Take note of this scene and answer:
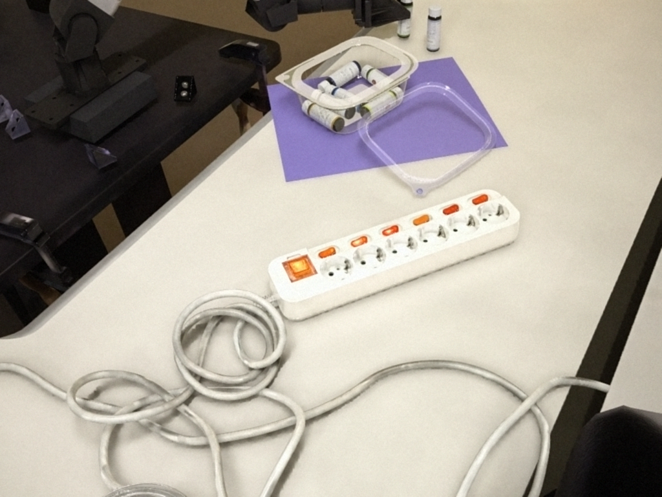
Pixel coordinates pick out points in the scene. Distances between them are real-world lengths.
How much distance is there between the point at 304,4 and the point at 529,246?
1.890 ft

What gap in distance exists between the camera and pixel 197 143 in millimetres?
2227

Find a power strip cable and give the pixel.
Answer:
(185, 362)

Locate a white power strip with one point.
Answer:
[321, 289]

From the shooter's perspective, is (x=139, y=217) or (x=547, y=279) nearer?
(x=547, y=279)

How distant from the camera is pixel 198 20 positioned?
2.848 metres

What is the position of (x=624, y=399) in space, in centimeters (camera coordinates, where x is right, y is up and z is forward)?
(29.6, -15.3, 66.2)

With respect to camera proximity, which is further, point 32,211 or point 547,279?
point 32,211

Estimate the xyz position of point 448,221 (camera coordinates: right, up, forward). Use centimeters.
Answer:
(14.5, 3.3, 80.9)

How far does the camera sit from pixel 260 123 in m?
1.055

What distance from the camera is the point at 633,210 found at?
85.1 centimetres

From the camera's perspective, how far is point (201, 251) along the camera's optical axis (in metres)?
0.851

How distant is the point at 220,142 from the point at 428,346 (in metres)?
1.643

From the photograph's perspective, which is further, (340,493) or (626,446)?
(340,493)

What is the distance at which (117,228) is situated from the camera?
1956mm

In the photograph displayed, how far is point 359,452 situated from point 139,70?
720 millimetres

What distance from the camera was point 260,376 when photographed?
0.712m

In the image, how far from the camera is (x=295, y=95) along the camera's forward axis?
1.088m

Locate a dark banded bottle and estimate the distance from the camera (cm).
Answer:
[352,68], 107.8 cm

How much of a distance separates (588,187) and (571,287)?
18.7 cm
